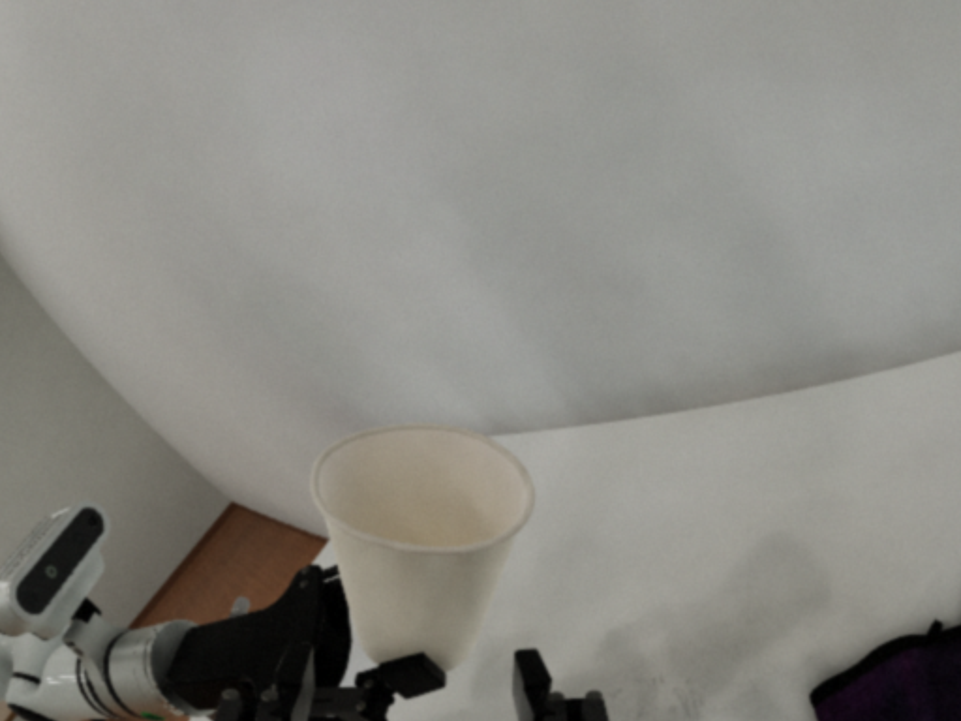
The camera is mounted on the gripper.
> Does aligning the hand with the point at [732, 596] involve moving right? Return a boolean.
True
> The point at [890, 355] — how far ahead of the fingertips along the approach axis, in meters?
0.156
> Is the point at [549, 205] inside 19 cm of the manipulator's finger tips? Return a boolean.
False
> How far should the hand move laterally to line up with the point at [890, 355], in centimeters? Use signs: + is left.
-36.5
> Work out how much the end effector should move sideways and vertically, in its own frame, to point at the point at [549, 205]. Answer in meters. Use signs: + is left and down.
(-0.105, -0.207)
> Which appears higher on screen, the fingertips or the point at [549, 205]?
The point at [549, 205]
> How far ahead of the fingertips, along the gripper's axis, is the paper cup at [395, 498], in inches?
2.7
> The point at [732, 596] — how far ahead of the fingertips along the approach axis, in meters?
0.139
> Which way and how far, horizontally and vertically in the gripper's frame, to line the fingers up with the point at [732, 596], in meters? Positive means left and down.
(-0.206, 0.069)
